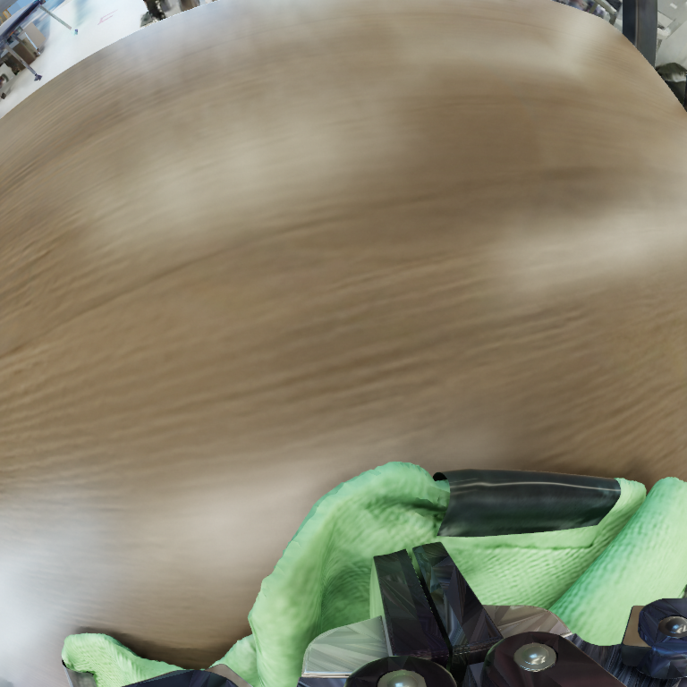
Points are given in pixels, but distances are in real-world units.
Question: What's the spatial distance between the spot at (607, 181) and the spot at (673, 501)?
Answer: 10.2 cm.

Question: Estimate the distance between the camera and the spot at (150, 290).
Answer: 7.7 cm.

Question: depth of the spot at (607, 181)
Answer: 8.2 cm.

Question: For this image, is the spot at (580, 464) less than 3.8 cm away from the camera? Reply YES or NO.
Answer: NO.

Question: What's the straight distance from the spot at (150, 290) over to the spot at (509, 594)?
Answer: 12.3 cm.

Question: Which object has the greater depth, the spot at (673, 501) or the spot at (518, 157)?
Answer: The spot at (518, 157).

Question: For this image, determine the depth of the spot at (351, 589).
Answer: 6.3 cm.

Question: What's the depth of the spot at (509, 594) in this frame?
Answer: 6.3 cm.

